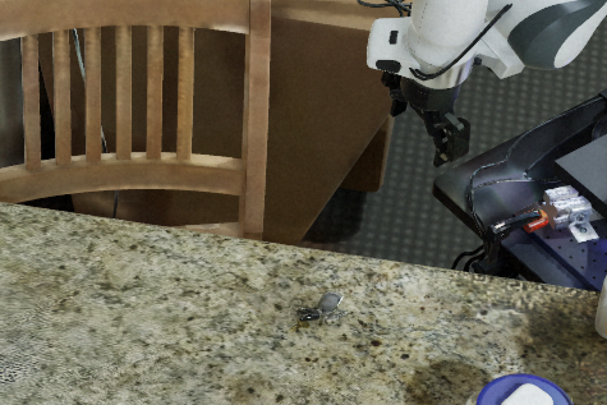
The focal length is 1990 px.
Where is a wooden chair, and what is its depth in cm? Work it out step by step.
Location: (36, 10)
Edge pixels: (23, 103), (268, 111)
Size in the image = sqrt((268 - 23)^2 + (111 - 103)^2) = 245 px
True size: about 36.0 cm
Distance = focal length * true size / size in the image = 1990 * 36.0 / 245 = 292.4 cm
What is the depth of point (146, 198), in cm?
378.6
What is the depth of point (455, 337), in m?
2.525
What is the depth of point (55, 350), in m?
2.440
